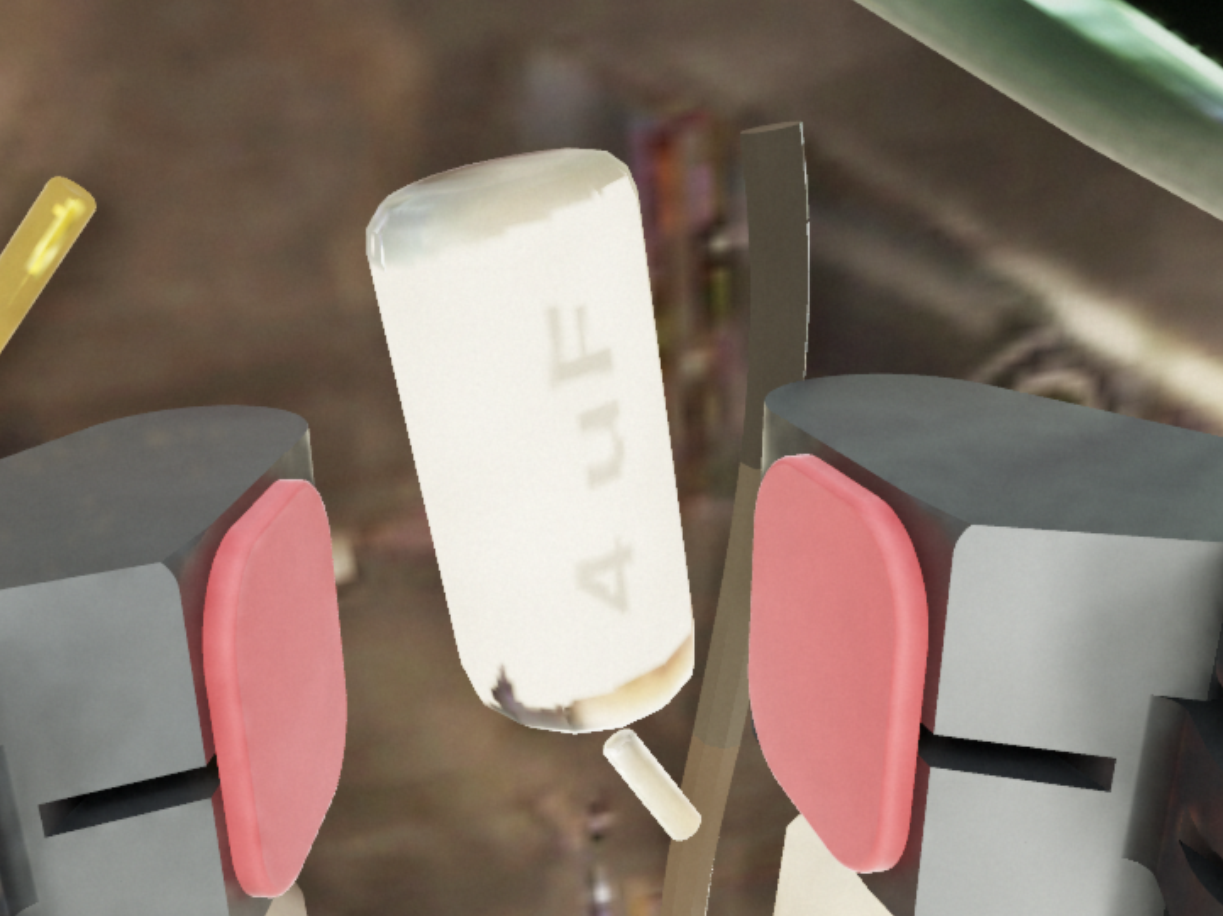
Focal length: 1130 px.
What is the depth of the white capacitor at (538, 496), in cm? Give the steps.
Actual size ≈ 6.1 cm
Opposite edges: (493, 159), (570, 732)
Apparent size = √((570 − 493)² + (732 − 159)²) = 578 px
Distance = focal length × actual size / apparent size = 1130 × 6.1 / 578 = 11.9 cm
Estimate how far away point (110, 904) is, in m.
0.089
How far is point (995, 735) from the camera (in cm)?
8.6
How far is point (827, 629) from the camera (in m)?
0.099
